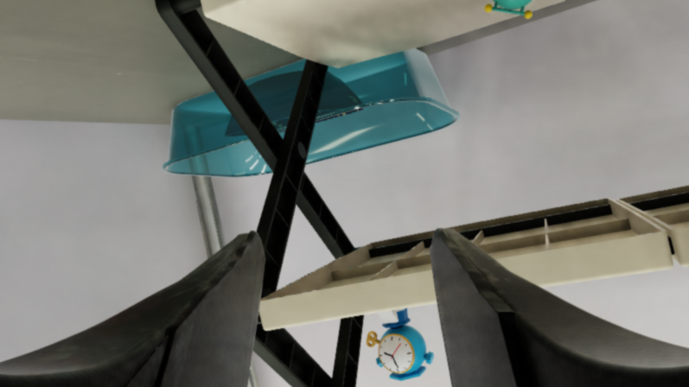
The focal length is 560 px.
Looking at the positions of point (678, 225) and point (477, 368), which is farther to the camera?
point (678, 225)

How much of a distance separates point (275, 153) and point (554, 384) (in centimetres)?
40.9

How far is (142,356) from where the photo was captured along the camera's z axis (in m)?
0.076

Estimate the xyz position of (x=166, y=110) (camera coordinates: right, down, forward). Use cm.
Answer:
(-22.7, -10.7, 71.9)

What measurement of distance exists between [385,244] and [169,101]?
0.319 m

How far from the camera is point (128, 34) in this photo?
0.438 meters

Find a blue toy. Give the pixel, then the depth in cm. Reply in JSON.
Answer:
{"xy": [396, 344], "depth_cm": 34.1}

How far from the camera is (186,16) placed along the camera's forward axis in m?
0.393

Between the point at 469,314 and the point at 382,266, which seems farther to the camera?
the point at 382,266

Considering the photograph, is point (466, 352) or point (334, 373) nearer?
point (466, 352)

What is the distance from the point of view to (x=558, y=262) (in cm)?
28.5

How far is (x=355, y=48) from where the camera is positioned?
19.83 inches

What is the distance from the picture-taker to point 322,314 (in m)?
0.331

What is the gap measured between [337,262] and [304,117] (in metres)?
0.139

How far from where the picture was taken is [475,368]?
0.347ft

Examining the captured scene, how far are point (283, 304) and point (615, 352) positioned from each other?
0.935ft

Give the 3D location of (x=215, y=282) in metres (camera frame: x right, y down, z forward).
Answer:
(-0.025, 0.017, 0.109)

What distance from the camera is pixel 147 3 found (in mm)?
389
